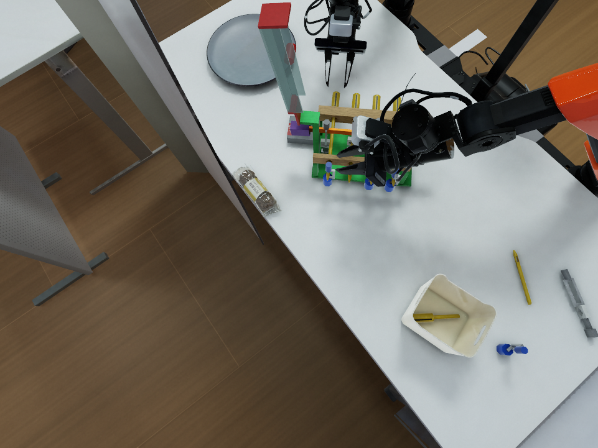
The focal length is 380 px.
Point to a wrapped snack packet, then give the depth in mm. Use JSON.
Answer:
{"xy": [265, 197], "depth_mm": 818}

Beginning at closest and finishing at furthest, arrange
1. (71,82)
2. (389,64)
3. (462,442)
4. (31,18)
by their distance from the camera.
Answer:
(462,442)
(389,64)
(31,18)
(71,82)

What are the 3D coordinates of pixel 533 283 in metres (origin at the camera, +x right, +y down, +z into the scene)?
(0.476, 0.119, 0.769)

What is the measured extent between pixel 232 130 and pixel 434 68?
52.5 cm

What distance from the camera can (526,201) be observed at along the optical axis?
820 mm

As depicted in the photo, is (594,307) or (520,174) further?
(520,174)

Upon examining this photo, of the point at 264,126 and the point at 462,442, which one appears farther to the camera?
the point at 264,126

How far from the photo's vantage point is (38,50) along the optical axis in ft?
3.303

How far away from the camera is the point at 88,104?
4.269 ft

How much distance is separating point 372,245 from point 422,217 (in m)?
0.128

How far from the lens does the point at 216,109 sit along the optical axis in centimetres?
92.7

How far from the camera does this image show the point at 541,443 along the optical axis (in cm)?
66.8

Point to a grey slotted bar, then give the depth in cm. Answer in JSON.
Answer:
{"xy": [580, 306], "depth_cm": 73.1}

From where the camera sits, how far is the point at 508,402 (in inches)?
27.92

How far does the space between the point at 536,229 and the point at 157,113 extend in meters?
1.139

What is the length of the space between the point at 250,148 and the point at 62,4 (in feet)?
1.723

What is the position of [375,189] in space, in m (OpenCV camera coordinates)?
(0.171, -0.080, 0.845)

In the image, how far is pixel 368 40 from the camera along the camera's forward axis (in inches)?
38.06

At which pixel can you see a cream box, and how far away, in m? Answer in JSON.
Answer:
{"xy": [440, 293], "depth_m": 0.754}

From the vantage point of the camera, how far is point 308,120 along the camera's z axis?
0.722m
